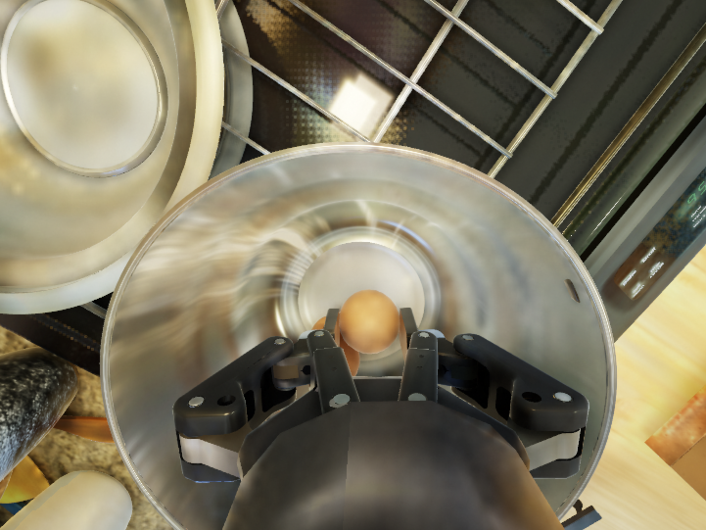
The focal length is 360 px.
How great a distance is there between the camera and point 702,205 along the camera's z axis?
287 millimetres

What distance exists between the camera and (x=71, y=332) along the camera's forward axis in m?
0.29

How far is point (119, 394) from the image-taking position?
0.491 feet

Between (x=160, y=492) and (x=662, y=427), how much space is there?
1.81 metres

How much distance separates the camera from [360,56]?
0.781 ft

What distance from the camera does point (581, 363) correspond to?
14.5 centimetres

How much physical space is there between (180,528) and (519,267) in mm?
187

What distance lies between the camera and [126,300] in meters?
0.14

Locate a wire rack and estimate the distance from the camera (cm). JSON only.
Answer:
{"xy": [591, 38], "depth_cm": 21.3}

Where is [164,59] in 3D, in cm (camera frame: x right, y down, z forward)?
(-11.3, -12.4, 21.3)

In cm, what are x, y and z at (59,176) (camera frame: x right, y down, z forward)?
(-19.6, -5.9, 24.0)

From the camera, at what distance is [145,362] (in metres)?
0.16

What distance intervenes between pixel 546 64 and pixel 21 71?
1.126 ft

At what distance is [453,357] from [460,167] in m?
0.08

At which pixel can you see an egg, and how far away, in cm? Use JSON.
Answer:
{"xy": [361, 313], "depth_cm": 19.6}

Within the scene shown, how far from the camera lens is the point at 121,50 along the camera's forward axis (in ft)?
0.72

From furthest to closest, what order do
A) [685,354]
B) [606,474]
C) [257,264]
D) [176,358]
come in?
[606,474], [685,354], [257,264], [176,358]

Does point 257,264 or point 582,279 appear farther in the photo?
point 257,264

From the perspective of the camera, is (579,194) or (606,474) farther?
(606,474)
